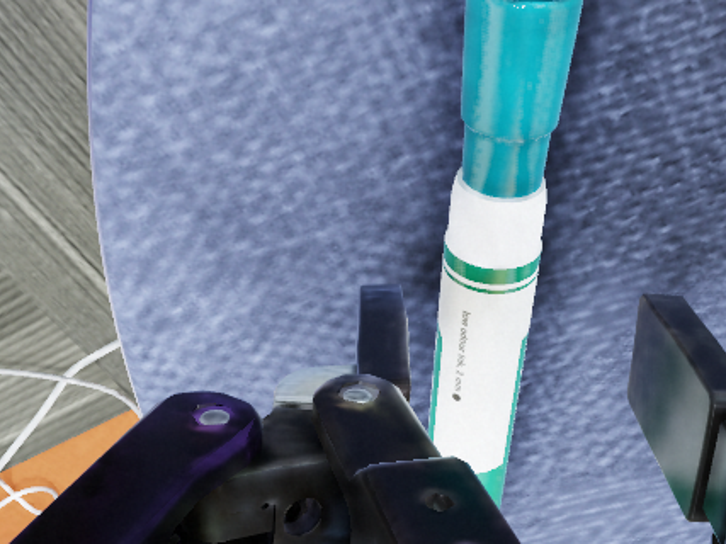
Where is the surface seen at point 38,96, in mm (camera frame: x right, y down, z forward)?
(-323, -175, 971)

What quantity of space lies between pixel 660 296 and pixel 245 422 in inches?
3.20

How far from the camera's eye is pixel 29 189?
103.5 centimetres

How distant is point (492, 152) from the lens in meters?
0.157

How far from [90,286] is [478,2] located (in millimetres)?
1023

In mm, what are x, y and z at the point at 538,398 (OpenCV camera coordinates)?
(38, 27, 211)

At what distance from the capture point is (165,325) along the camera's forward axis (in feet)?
0.646

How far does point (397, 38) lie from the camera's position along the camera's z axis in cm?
16.1

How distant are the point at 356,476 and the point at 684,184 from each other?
102mm

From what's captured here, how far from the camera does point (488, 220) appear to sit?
163mm

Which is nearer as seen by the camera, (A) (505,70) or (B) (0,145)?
(A) (505,70)

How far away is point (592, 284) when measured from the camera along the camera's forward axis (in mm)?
193

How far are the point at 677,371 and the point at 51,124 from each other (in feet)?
3.054

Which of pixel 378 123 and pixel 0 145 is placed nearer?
pixel 378 123

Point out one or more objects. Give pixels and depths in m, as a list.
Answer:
- marker [493, 272]: 0.169 m

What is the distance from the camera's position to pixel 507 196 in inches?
6.36

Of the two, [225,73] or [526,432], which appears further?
[526,432]

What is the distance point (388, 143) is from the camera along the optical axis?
0.568 ft
